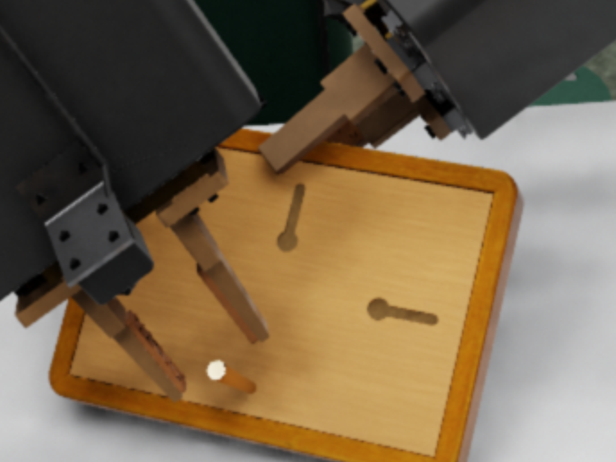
Q: What distance separates the surface at x=462, y=24 from the camera? Reply in plain English.
A: The z-distance from the camera to the surface at x=462, y=24 is 24.9 inches.
Q: I'd like to know the distance between the surface at x=462, y=24 and the surface at x=240, y=437. Reply in plain English.
A: In the real scene, the surface at x=462, y=24 and the surface at x=240, y=437 are separated by 7.0 inches, point to point.
Q: If I'm looking through this camera, how far away is the surface at x=18, y=307? Reply in plain English.
A: The z-distance from the camera to the surface at x=18, y=307 is 24.3 inches.
